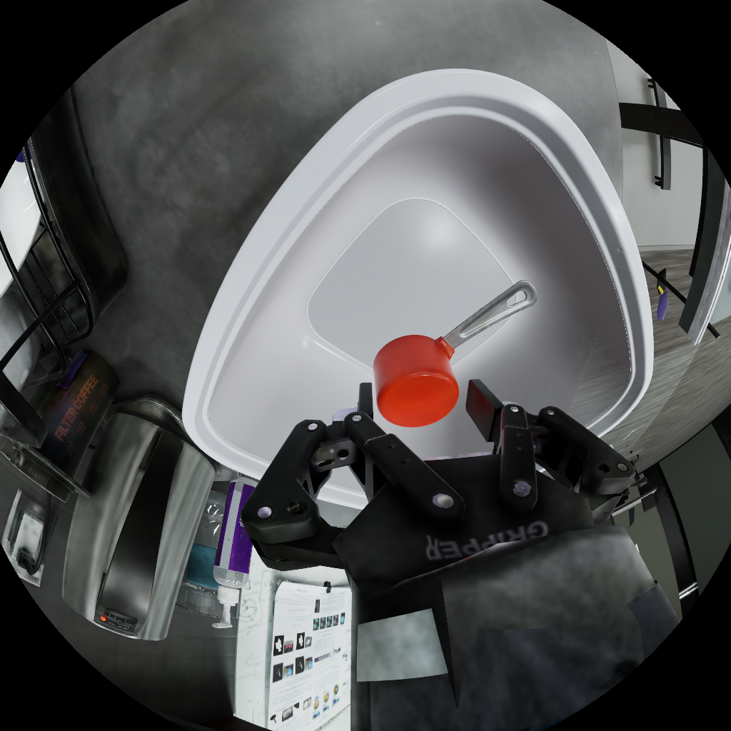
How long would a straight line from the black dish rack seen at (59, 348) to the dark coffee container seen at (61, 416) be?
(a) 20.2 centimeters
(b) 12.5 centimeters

(b) 12.5 centimeters

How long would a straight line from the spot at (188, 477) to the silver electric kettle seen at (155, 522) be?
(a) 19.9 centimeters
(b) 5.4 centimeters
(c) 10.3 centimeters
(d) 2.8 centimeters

(c) 10.3 centimeters

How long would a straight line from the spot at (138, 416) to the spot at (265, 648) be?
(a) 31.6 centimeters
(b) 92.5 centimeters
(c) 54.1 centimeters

(b) 92.5 centimeters

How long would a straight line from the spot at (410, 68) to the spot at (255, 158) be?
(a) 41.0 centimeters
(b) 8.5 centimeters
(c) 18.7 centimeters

(b) 8.5 centimeters

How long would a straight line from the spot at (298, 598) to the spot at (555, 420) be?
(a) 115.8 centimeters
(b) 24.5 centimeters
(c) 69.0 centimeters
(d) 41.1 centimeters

(a) 115.8 centimeters

